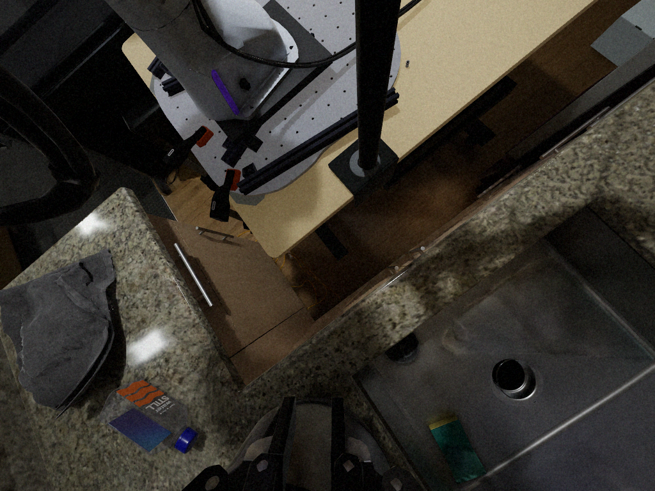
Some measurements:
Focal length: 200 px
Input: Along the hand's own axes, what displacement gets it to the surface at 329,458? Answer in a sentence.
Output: The hand-frame displacement from the fingertips to the surface at 329,458 is 11 mm right, 146 mm down and 109 mm forward.
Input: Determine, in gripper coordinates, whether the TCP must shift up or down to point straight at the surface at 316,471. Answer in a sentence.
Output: In the gripper frame, pointing straight at the surface at 316,471 requires the gripper to move down.
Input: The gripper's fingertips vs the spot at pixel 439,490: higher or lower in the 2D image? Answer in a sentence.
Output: In the 2D image, the gripper's fingertips appear higher than the spot at pixel 439,490.
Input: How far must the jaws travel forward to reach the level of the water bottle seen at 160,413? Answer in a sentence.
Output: Only counting the approach direction, the water bottle seen at 160,413 is forward of the fingertip plane by 248 mm.
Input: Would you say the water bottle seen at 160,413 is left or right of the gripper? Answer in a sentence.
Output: Horizontally, the water bottle seen at 160,413 is offset from the gripper to the left.
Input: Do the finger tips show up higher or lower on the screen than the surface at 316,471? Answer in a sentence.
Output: In the photo, the finger tips appear higher than the surface at 316,471.
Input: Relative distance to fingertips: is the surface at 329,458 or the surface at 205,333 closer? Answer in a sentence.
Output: Between the surface at 329,458 and the surface at 205,333, the closer to the fingers is the surface at 329,458.
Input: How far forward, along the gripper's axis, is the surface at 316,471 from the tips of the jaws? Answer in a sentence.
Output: In the pointing direction, the distance still to close between the jaws and the surface at 316,471 is 92 mm.
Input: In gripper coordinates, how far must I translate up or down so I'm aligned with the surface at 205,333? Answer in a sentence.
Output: The gripper's vertical error to the surface at 205,333, expressed in its own frame, is 81 mm down.
